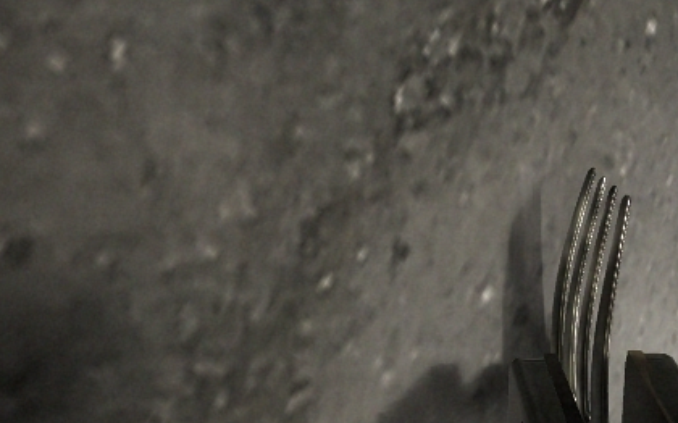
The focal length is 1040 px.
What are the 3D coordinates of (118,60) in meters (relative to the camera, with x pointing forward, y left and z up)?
(0.138, 0.029, 0.020)

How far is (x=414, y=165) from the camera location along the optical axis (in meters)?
0.172

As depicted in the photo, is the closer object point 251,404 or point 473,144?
point 251,404

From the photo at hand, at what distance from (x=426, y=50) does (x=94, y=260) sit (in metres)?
0.065

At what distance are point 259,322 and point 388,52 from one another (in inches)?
1.86

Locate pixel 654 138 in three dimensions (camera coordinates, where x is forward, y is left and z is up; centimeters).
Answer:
(21.1, -6.5, 1.5)

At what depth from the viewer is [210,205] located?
149mm

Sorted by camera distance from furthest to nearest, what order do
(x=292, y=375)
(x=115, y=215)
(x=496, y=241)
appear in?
(x=496, y=241), (x=292, y=375), (x=115, y=215)

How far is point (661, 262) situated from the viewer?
21.8 cm

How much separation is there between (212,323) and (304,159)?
2.8cm

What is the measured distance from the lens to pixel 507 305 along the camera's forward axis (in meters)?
0.190

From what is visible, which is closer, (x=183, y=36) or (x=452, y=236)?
(x=183, y=36)

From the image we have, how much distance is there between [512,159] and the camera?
0.611ft

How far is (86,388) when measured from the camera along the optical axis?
0.461 feet

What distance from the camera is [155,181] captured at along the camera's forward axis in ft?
0.471

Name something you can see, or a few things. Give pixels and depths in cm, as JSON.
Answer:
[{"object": "fork", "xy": [562, 328], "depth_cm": 19.1}]

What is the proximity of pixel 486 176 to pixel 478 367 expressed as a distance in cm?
3.5

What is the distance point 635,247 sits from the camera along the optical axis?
212mm
